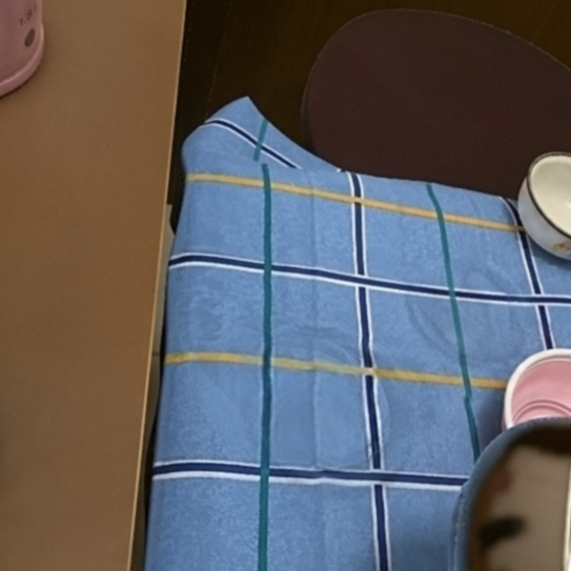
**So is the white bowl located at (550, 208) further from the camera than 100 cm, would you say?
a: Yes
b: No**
b

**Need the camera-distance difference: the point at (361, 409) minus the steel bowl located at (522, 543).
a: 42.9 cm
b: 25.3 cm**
b

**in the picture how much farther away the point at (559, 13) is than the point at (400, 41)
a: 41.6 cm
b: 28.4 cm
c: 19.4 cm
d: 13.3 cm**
a

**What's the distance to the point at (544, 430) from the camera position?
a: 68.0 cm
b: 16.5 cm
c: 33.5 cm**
c

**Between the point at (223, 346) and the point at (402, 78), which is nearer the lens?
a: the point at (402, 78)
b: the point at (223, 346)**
b

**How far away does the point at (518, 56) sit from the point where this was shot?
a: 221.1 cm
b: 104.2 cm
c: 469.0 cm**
b

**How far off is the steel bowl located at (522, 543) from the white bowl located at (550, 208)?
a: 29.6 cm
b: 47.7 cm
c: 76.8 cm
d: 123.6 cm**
b

